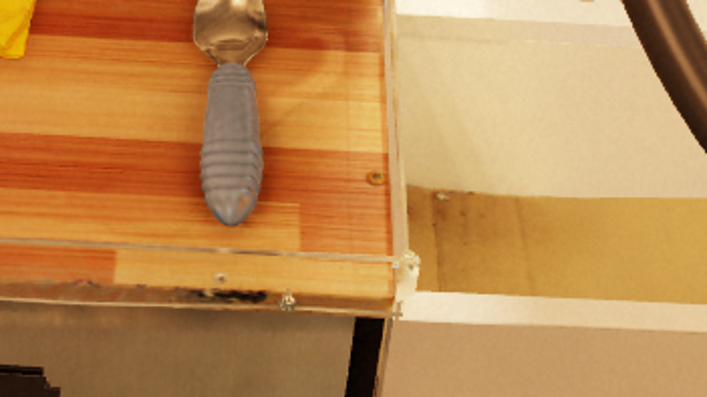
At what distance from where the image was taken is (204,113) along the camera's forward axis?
907 millimetres

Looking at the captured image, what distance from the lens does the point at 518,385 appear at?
0.885 metres

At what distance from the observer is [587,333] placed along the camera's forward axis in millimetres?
864

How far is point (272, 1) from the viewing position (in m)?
0.960

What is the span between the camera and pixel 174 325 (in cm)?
86.6

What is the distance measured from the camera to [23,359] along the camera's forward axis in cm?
88.1

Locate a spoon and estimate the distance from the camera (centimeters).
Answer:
(218,37), 93.8 centimeters

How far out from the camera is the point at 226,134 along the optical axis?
877 millimetres

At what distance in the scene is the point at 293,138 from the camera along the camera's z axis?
35.50 inches

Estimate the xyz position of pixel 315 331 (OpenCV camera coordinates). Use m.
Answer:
(-0.014, 0.050, 0.867)
